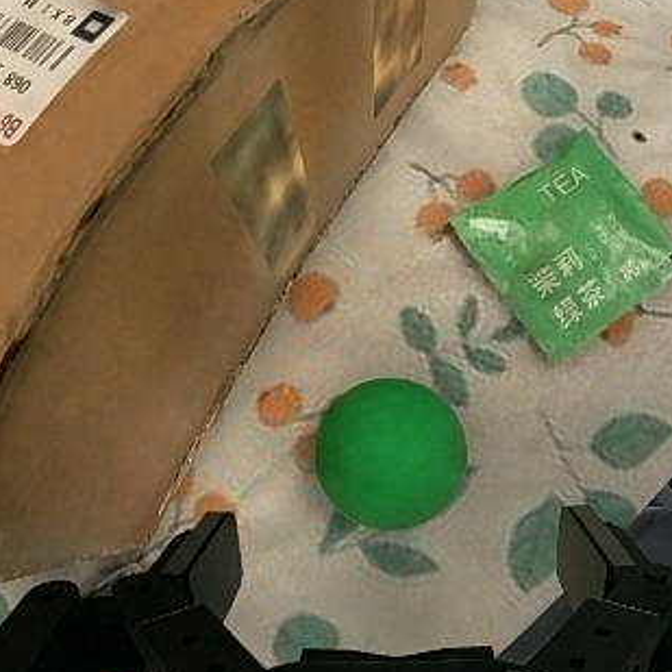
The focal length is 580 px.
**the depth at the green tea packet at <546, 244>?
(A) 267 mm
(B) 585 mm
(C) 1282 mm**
A

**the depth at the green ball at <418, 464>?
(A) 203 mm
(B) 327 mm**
A

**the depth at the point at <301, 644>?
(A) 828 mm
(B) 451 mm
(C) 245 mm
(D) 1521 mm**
C

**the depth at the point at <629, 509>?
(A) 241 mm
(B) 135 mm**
A

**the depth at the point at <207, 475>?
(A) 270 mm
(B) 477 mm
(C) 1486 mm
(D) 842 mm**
A

